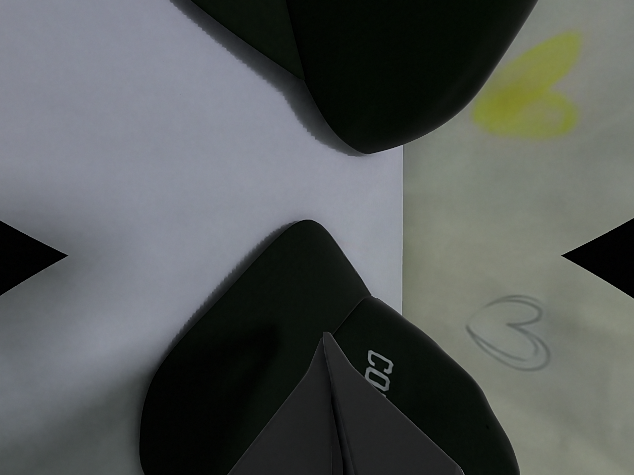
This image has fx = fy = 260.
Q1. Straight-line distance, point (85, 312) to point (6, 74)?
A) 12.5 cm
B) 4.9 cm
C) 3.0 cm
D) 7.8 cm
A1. D

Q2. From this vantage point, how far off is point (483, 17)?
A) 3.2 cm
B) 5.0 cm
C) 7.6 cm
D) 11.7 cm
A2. D

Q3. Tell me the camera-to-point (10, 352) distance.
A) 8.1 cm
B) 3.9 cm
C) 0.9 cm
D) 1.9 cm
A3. A

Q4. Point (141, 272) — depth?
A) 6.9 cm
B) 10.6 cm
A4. B

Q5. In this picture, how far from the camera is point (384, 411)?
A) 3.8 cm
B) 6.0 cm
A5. B

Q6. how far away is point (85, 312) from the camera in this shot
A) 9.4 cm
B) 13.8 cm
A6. A

